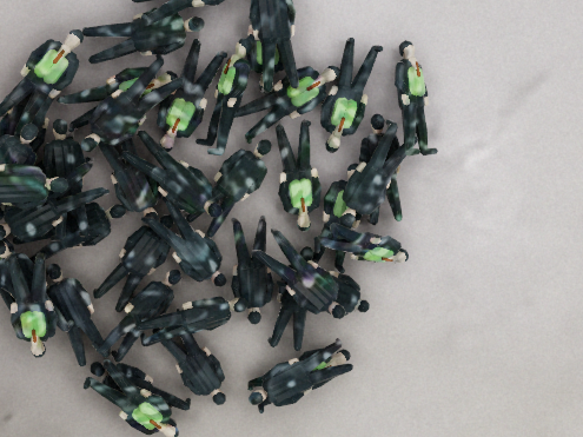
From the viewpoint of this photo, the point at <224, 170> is 0.237 meters away.
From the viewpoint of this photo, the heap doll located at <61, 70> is 0.216 meters away.
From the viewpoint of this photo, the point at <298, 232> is 0.252 meters away.
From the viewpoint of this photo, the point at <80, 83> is 0.229 meters away.
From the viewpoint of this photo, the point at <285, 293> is 0.250 meters away.
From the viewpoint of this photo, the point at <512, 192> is 0.260 meters away.
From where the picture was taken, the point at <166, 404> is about 0.249 meters away.
